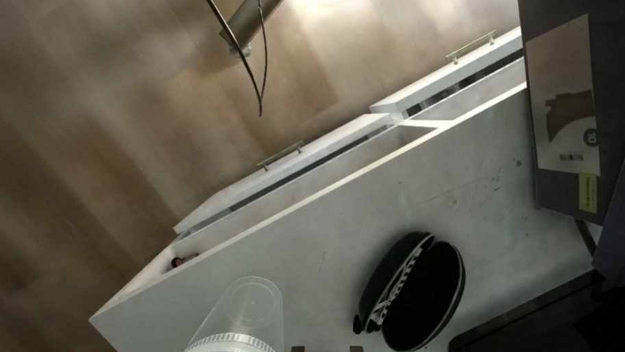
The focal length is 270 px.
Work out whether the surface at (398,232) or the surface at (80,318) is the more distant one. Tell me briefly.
Farther: the surface at (80,318)

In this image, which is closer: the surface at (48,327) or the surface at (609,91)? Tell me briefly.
the surface at (609,91)

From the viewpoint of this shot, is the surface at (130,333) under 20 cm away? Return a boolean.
False

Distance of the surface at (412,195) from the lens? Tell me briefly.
Maybe 35 cm.

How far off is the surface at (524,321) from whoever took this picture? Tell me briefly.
33 cm or so.

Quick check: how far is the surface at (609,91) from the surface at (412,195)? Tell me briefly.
About 21 cm.

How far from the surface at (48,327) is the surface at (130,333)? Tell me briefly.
Somewhere around 106 cm.

